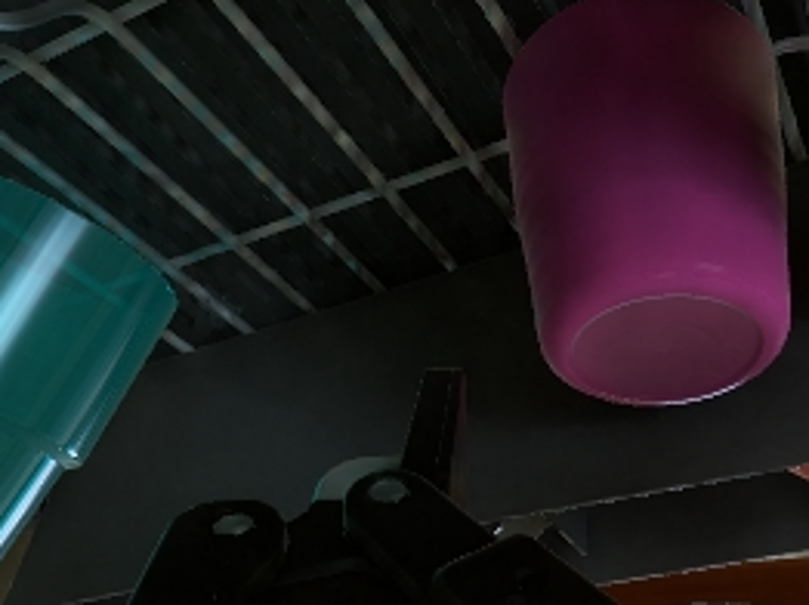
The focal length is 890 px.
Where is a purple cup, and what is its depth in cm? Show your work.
Pixel: (625, 121)
Edge pixels: (516, 211), (784, 181)
Size in the image = √((784 − 516)² + (211 − 181)²) = 270 px
Actual size ≈ 6.4 cm
Distance = focal length × actual size ÷ size in the image = 890 × 6.4 ÷ 270 = 21.1 cm
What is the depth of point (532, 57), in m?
0.229
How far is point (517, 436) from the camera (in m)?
0.250
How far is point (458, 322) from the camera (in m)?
0.291
